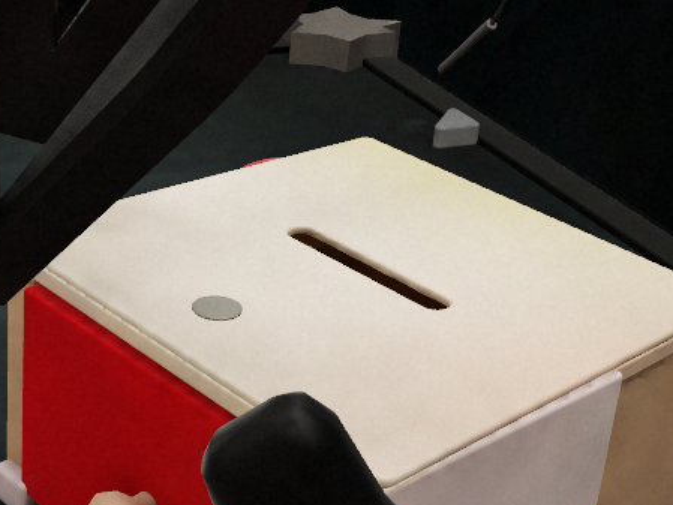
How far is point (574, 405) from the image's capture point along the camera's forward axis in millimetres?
383

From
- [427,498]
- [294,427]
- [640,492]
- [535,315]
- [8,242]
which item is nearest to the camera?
[8,242]

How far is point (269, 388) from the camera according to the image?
36.5 cm

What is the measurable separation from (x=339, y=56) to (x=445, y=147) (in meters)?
0.12

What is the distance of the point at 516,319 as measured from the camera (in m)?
0.41

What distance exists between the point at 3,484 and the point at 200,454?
10.0 cm

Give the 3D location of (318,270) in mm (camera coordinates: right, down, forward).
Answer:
(-5, 5, 425)

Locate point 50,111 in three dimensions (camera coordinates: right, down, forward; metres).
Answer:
(-0.048, -0.024, 0.257)

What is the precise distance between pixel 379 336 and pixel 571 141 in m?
0.48

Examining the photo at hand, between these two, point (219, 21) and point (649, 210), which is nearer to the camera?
point (219, 21)

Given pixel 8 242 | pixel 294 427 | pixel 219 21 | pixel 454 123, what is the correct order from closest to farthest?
pixel 219 21 → pixel 8 242 → pixel 294 427 → pixel 454 123

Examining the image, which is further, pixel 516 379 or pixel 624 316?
pixel 624 316

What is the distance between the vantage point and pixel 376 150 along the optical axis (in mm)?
511

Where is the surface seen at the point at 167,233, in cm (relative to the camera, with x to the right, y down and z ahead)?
(-4.8, -0.6, 43.7)

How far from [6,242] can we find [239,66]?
47 millimetres

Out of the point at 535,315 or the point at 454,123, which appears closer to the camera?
the point at 535,315

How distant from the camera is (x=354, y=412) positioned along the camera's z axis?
35.9 cm

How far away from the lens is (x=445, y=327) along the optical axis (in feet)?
1.32

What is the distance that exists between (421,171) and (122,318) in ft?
0.46

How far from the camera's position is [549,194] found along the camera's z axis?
0.72 metres

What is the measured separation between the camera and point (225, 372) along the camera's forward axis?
0.37 m

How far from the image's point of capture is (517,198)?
70.8 cm

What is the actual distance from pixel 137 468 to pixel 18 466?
6.8 centimetres
